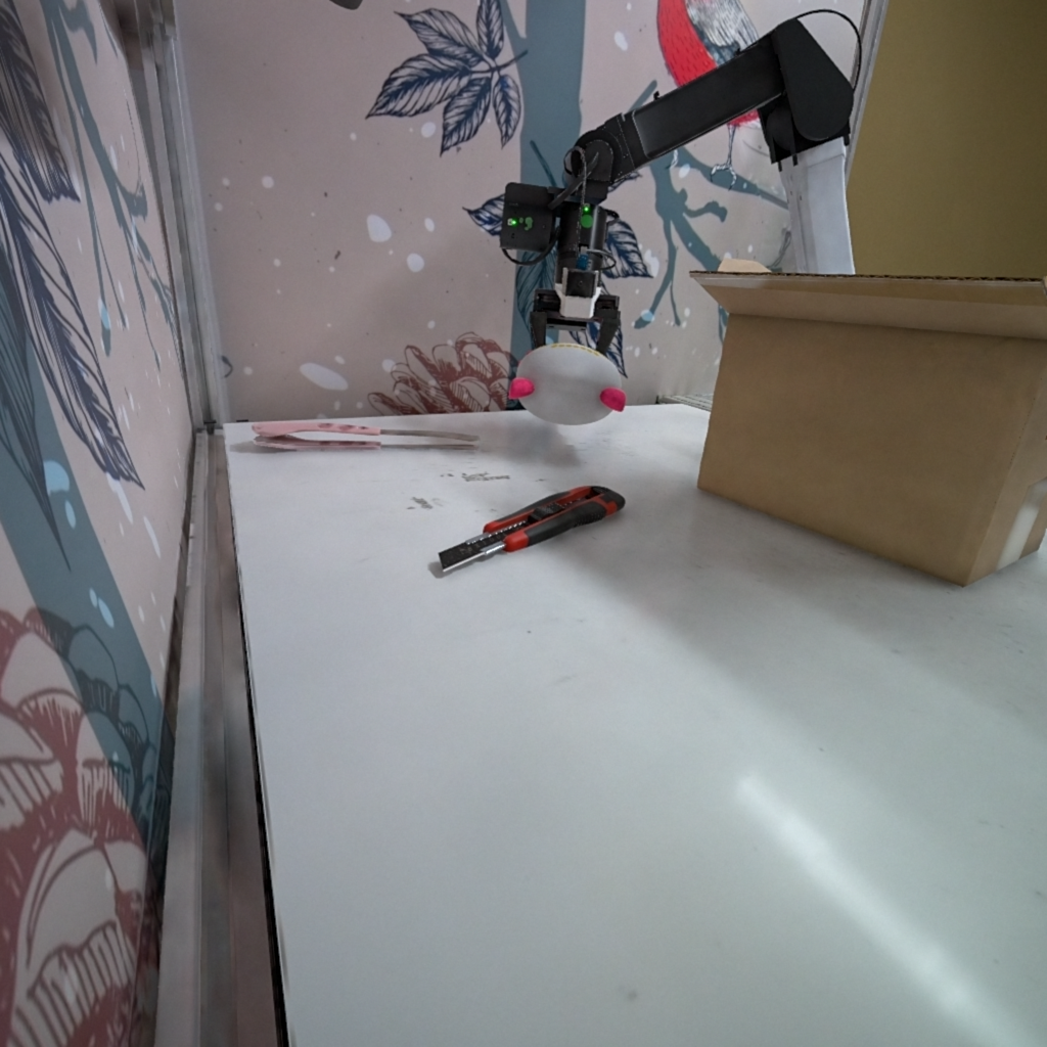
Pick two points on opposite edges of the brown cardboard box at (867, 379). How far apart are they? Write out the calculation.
True span: about 19.6 cm
Endpoints: (858, 548), (874, 275)
Span in the image = sqrt((874 - 858)^2 + (548 - 275)^2) = 273 px
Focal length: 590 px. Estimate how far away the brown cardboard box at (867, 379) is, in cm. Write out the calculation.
Distance = focal length * true span / span in the image = 590 * 19.6 / 273 = 42.4 cm
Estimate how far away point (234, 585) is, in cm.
38.5
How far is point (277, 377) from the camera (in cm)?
79.1
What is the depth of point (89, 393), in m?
0.287
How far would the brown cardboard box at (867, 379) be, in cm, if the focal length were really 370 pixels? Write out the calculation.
Distance = focal length * true span / span in the image = 370 * 19.6 / 273 = 26.6 cm
